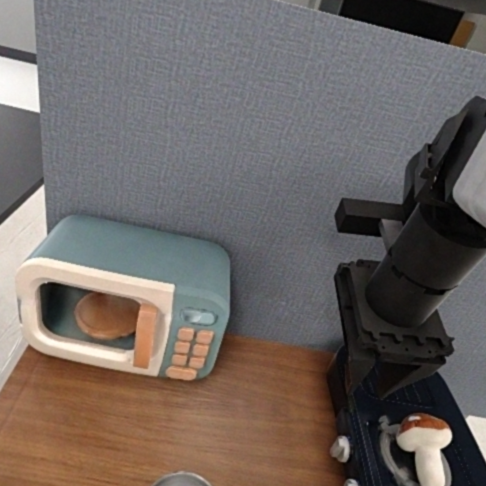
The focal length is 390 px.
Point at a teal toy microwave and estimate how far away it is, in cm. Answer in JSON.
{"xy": [123, 273], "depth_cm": 41.4}
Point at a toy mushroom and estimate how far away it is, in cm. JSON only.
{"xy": [420, 437], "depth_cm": 41.1}
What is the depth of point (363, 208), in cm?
38.3
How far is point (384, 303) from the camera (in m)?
0.326
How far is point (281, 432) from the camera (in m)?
0.473
